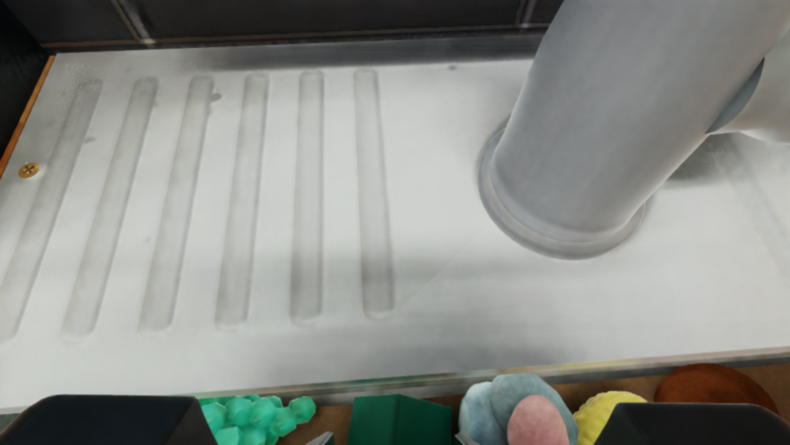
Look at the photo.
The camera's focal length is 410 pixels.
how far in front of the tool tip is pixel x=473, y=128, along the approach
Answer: Pixel x=473, y=128: 1.0 in.
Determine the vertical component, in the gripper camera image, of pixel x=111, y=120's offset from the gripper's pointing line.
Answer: Around 4.4 in up, I think.
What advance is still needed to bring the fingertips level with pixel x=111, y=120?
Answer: Something like 1.0 in.
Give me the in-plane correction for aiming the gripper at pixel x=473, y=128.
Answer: 1.0 in right and 4.3 in up, then it's aligned.
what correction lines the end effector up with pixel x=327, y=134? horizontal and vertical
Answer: About 0.8 in left and 4.2 in up.
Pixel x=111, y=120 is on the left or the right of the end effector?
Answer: Hmm, left.
